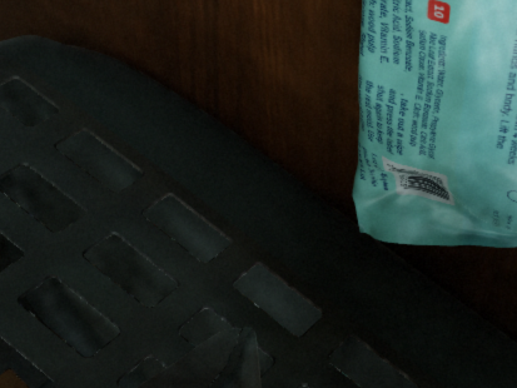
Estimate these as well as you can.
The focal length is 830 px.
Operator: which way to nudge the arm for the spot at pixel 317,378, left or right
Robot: left
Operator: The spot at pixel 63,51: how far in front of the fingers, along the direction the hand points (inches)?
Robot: ~8 in
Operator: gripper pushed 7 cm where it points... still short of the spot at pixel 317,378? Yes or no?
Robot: yes
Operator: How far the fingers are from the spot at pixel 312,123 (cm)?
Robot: ~19 cm
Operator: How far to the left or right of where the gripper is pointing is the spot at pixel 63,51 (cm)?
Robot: 12 cm left
